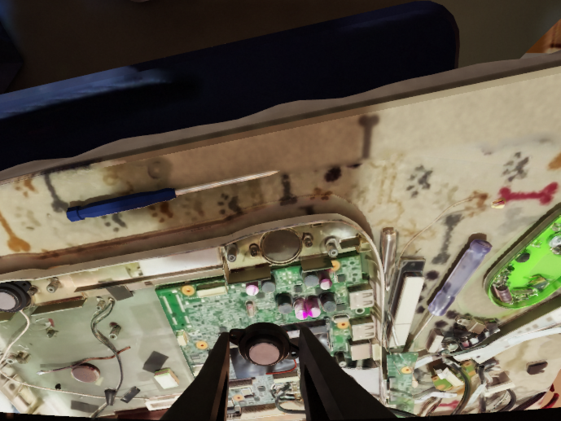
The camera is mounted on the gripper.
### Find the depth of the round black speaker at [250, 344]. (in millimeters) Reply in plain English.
That's 128 millimeters.

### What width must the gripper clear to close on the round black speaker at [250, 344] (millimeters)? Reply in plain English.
Just about 23 millimeters.

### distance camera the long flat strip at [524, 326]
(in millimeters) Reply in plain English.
I'd estimate 202 millimeters.

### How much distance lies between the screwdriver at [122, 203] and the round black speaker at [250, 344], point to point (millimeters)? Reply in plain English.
Around 96 millimeters, point to point.

